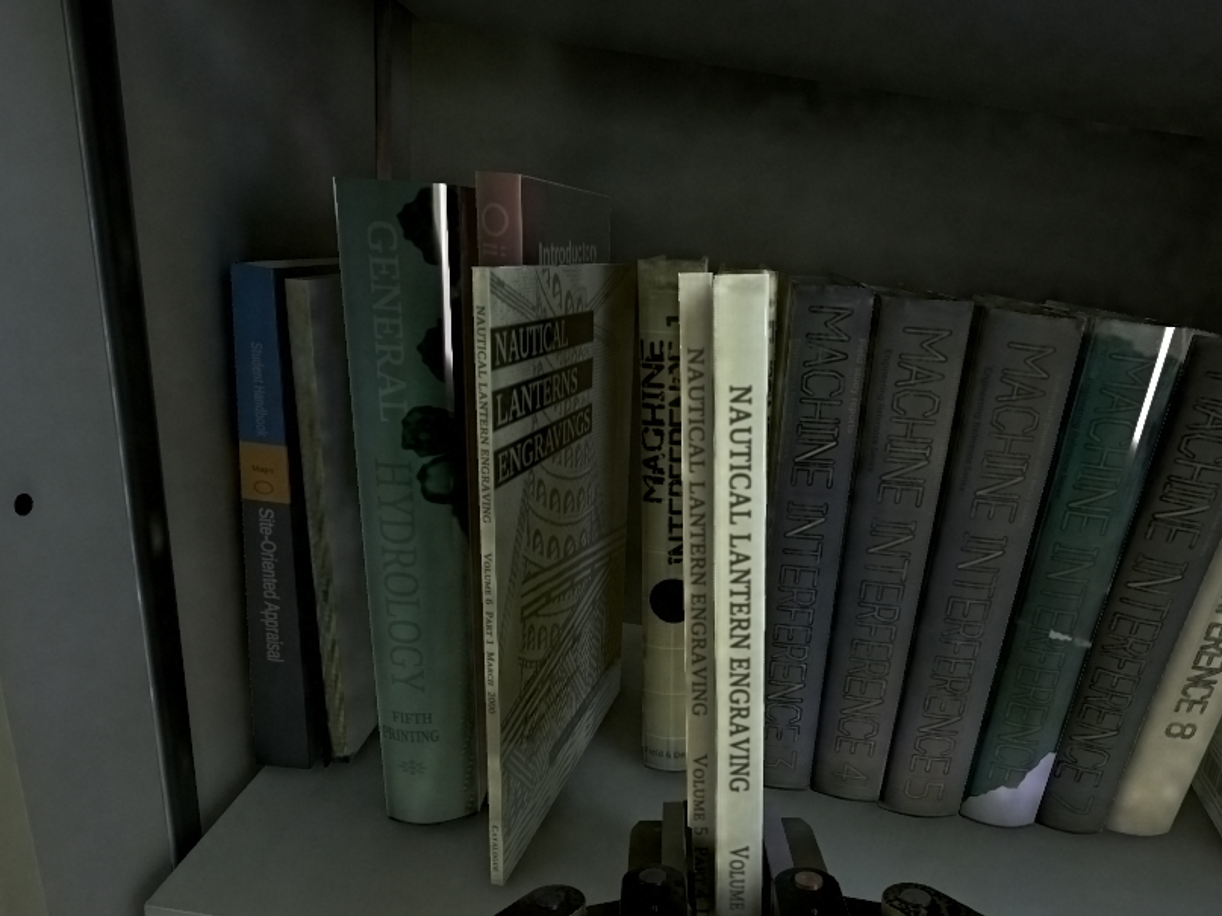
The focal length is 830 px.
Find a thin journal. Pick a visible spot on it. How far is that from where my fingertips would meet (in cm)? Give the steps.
Where the fingertips would meet: pixel (718, 838), depth ≈ 19.8 cm
Thin journal: pixel (529, 541), depth ≈ 32.6 cm
Ahead = object depth - fingertip depth = 32.6 - 19.8 = 12.8 cm
Right of the fingertips ≈ -6.7 cm
Down from the fingertips ≈ -7.5 cm
Straight-line distance = sqrt(ahead^2 + right^2 + down^2) = sqrt(12.8^2 + (-6.7)^2 + (-7.5)^2) = 16.3 cm
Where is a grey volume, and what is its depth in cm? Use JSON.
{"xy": [1192, 461], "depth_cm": 36.4}
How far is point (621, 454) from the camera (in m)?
0.439
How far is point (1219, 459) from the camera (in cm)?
36.2
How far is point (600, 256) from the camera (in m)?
0.440
